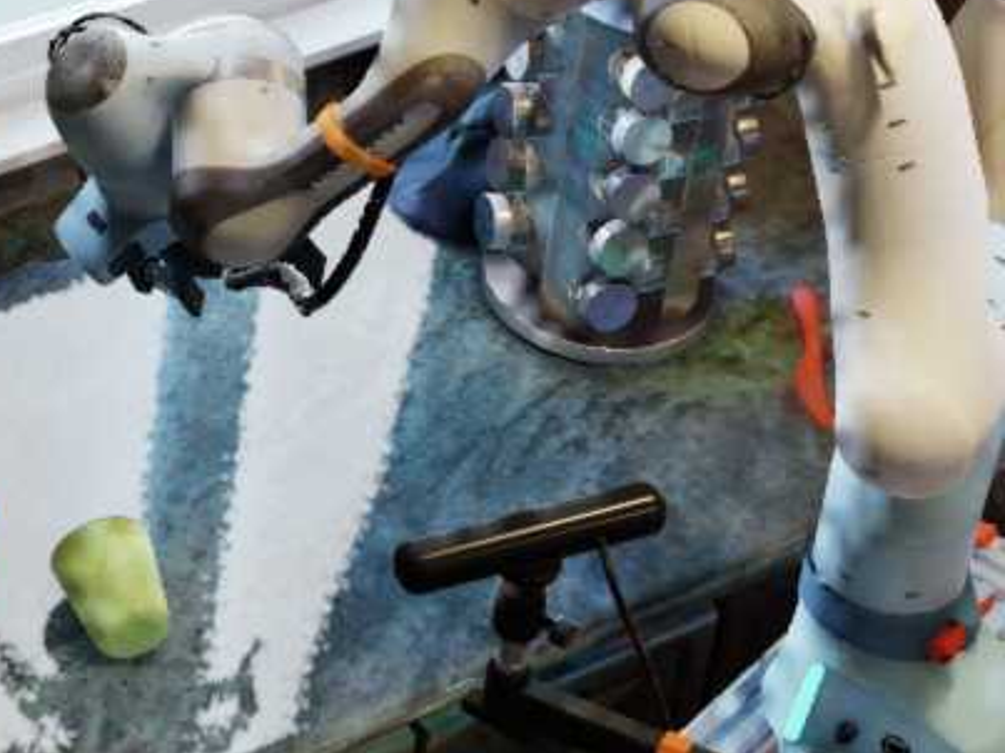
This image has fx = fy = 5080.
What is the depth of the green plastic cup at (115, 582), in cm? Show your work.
Real size ≈ 10.5 cm
Edge pixels: (86, 523), (149, 650)
Size in pixels = sqrt((149 - 86)^2 + (650 - 523)^2) = 142 px
Depth = focal length * real size / size in pixels = 5080 * 10.5 / 142 = 375.6 cm
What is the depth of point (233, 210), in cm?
352.3
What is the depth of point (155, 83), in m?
3.58
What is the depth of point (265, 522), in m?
3.90
